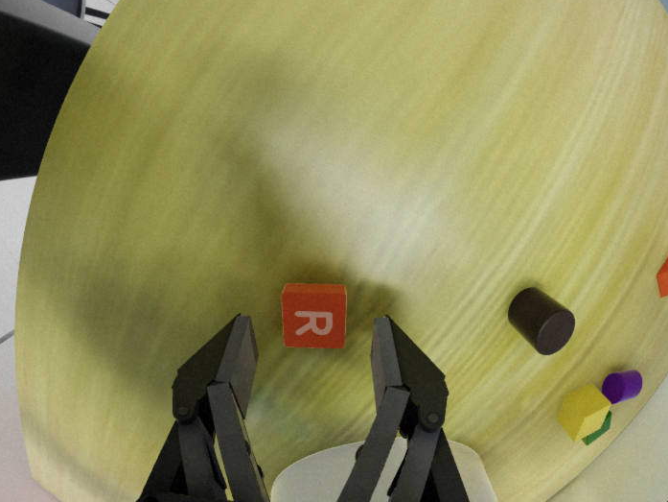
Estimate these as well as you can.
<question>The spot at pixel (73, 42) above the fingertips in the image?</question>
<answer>Yes.</answer>
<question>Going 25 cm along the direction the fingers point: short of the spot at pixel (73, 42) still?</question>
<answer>No.</answer>
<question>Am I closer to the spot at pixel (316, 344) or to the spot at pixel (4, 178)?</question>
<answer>The spot at pixel (316, 344).</answer>
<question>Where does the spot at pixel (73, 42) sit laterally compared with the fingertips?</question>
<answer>20.9 cm to the left.</answer>
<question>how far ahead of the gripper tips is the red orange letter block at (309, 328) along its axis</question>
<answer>0.7 cm.</answer>
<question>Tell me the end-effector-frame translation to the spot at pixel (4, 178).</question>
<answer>29.2 cm to the left, 6.9 cm up, 7.3 cm forward.</answer>
